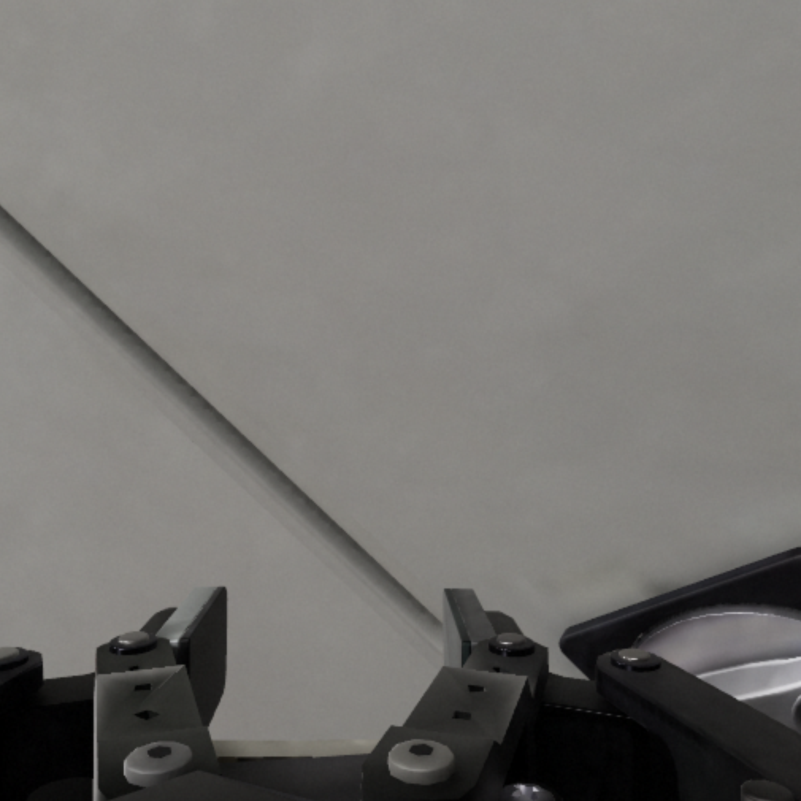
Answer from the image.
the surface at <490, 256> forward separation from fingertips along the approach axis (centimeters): 2.0
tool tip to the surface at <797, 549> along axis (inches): 1.7
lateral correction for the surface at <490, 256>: right
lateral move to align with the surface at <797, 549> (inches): right 4.7
